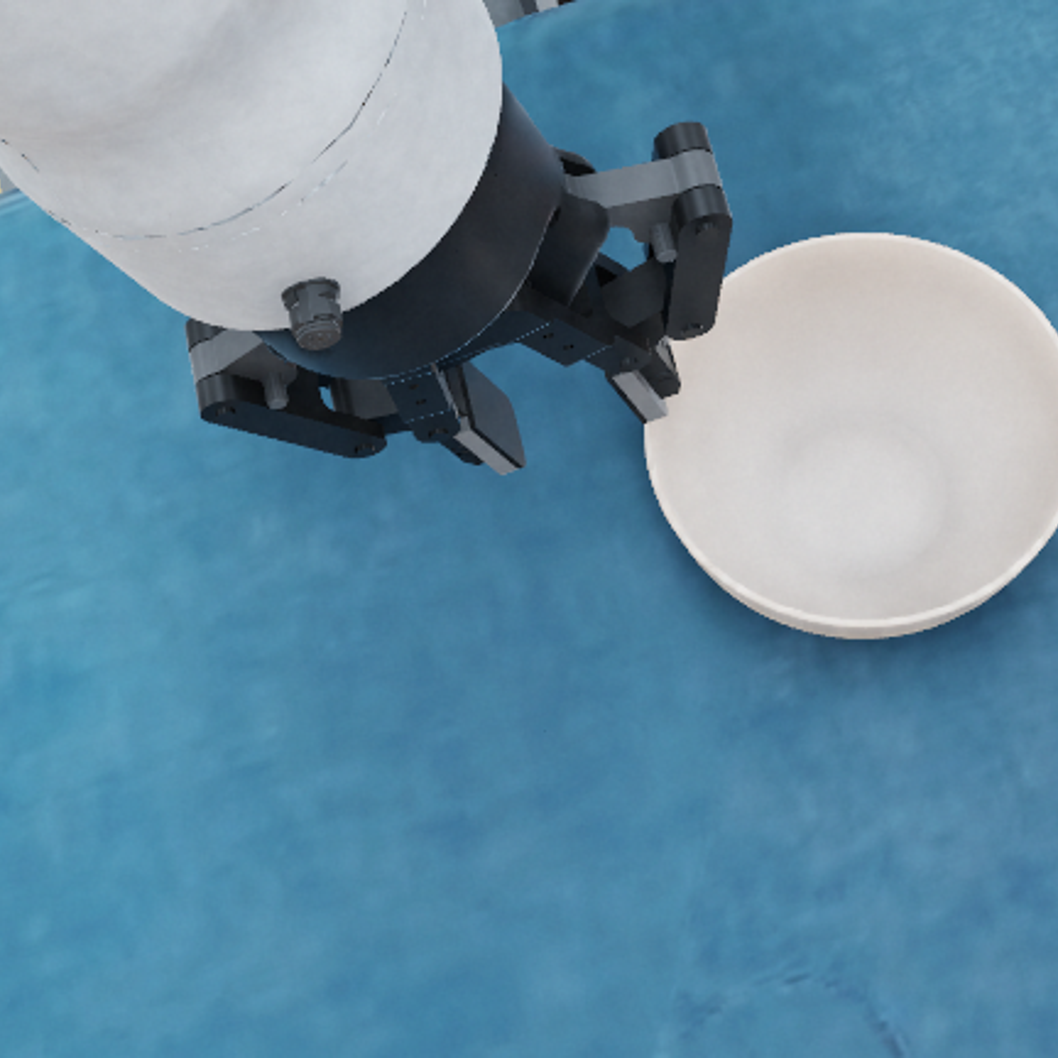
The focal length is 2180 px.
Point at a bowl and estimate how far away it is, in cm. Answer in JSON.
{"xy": [907, 402], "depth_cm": 64.4}
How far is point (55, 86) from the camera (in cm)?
33.3
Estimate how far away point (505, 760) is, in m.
0.637
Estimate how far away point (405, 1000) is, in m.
0.617
